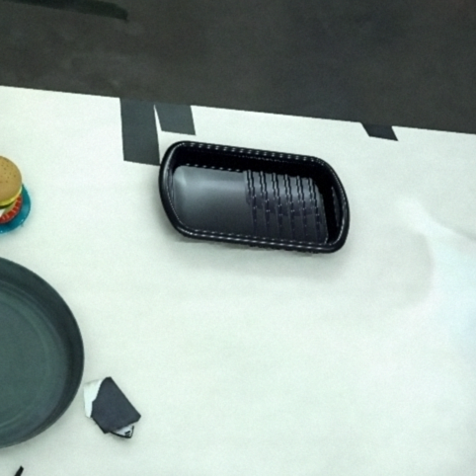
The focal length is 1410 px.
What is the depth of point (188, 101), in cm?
291.6
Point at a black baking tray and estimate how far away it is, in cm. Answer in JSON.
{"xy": [230, 187], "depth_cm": 181.5}
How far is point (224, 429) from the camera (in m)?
1.61
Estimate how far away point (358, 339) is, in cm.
172.8
